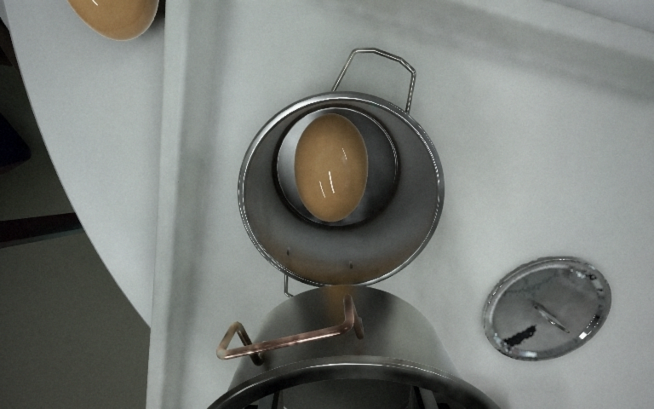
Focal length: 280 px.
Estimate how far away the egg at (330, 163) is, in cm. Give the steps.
Physical span ≈ 6.1 cm
Edges: (330, 113), (330, 221)
Span in pixels = 221 - 113 = 108 px
Depth = focal length * physical span / span in pixels = 280 * 6.1 / 108 = 15.8 cm
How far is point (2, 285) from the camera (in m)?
1.087
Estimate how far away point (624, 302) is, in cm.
23.2
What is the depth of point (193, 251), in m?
0.210
